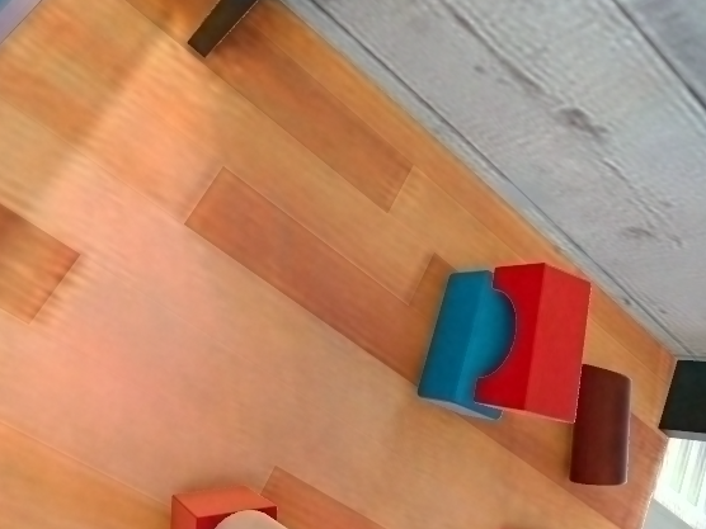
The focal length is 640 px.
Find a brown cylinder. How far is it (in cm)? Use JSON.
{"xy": [588, 431], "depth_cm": 32.1}
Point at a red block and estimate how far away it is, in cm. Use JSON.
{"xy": [528, 382], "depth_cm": 24.9}
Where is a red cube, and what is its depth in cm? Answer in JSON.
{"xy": [203, 509], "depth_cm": 21.6}
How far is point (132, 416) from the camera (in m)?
0.230
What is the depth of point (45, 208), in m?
0.224
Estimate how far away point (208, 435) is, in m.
0.243
